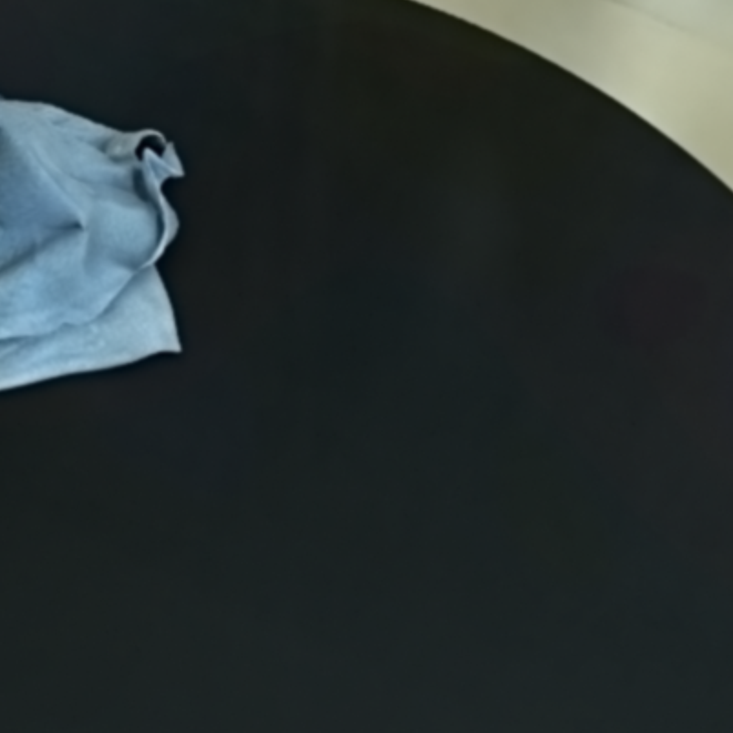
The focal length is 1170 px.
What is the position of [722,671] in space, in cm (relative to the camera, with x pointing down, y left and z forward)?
(17.9, -20.9, 69.8)

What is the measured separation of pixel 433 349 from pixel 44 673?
34.1 centimetres

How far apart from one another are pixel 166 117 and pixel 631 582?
487 millimetres

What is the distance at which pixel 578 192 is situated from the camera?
37.70 inches

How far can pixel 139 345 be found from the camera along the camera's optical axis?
0.739 metres

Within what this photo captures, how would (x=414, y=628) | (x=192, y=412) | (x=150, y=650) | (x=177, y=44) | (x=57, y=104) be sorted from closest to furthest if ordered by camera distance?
1. (x=150, y=650)
2. (x=414, y=628)
3. (x=192, y=412)
4. (x=57, y=104)
5. (x=177, y=44)

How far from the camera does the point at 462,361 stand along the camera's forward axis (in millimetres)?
807

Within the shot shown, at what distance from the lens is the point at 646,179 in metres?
0.990

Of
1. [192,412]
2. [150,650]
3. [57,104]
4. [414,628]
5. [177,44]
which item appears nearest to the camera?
[150,650]

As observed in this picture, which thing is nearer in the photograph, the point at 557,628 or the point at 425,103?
the point at 557,628

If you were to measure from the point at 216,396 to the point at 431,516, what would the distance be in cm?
15.4

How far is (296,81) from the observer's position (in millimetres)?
965

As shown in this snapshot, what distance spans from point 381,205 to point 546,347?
0.170 meters

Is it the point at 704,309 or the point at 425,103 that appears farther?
the point at 425,103

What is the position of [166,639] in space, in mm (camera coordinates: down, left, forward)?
(145, 107, 628)

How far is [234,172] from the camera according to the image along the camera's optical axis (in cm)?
87.6

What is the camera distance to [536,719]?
650 mm

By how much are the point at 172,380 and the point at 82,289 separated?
8.3cm

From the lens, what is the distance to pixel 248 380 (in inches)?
29.64

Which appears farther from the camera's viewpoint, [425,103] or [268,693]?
[425,103]

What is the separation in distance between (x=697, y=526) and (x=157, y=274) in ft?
1.288

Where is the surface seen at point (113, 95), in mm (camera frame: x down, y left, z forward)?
(-212, 197, 900)

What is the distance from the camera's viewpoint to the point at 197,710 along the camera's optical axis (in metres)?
0.608
